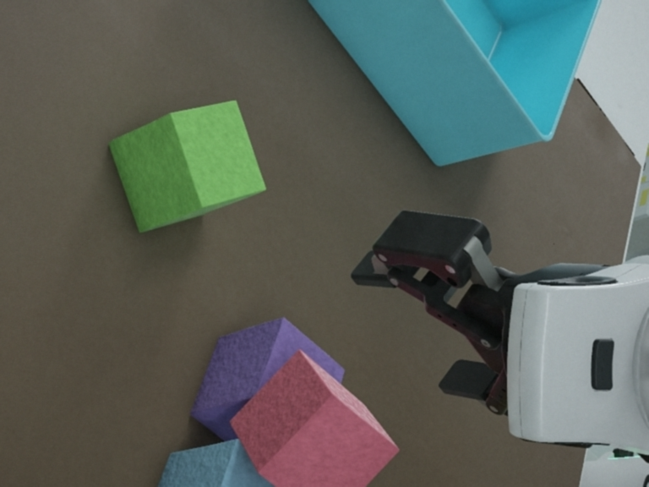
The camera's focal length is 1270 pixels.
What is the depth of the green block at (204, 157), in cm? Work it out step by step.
True size: about 8.6 cm
Edge pixels: (123, 186), (250, 141)
Apparent size = sqrt((250 - 123)^2 + (186 - 141)^2) = 135 px
Depth = focal length * true size / apparent size = 1270 * 8.6 / 135 = 80.9 cm
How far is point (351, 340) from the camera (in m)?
0.947
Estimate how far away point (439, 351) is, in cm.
102.4
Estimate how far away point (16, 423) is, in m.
0.715
